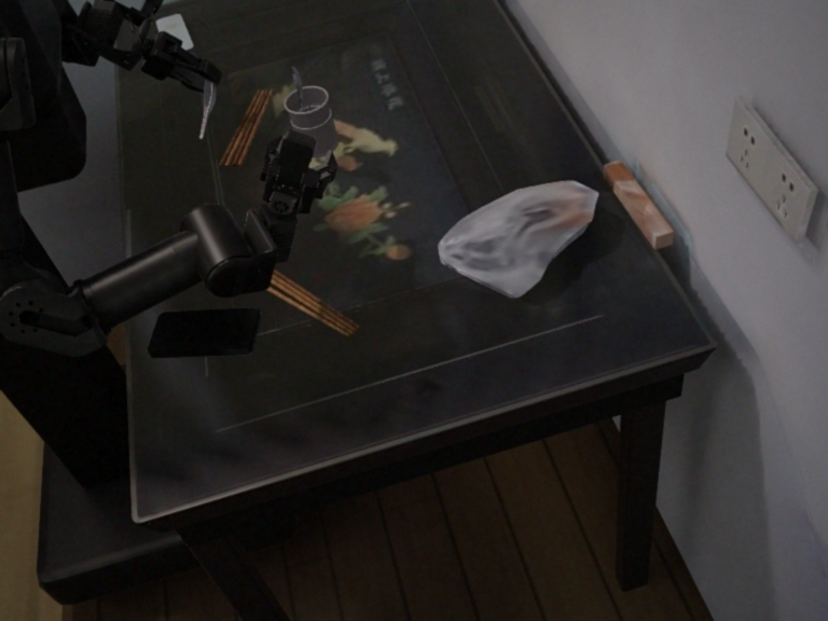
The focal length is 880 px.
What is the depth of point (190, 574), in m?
2.062
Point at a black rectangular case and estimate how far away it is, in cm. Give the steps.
Position in the image: (231, 336)
Edge pixels: (152, 334), (258, 330)
Span in pixels = sqrt((258 - 152)**2 + (334 - 330)**2) = 106 px
Physical span ~ 17.5 cm
Distance = focal length * physical span / span in pixels = 880 * 17.5 / 106 = 145.3 cm
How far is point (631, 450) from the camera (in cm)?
146.3
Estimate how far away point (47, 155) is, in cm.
136.2
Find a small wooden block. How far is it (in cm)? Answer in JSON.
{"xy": [636, 201], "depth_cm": 142.4}
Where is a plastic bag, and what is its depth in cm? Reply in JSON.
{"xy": [481, 242], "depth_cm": 140.7}
